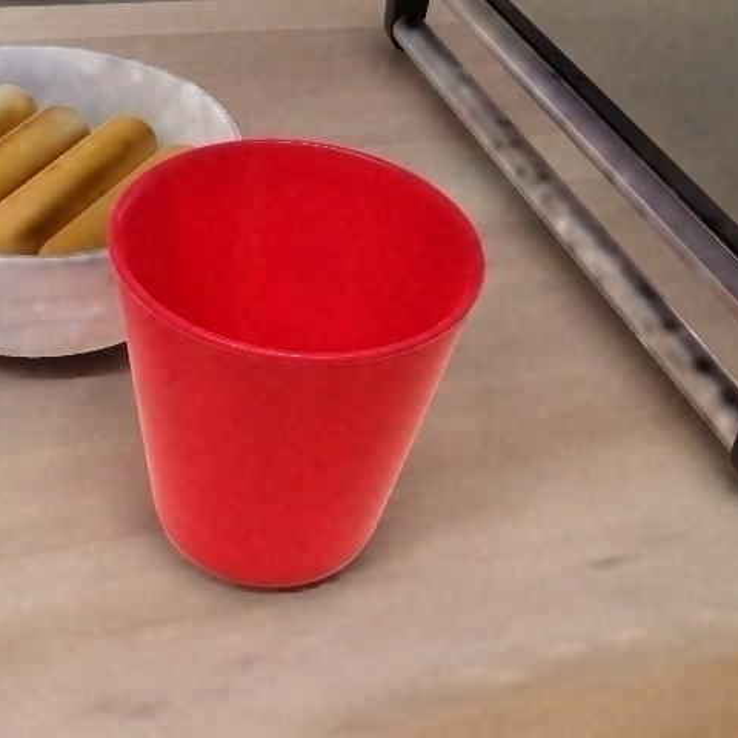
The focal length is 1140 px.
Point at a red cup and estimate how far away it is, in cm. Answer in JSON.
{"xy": [266, 440], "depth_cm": 22.1}
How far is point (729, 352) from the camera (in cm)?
35.5
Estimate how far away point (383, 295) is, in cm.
26.9
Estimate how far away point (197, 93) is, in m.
0.340
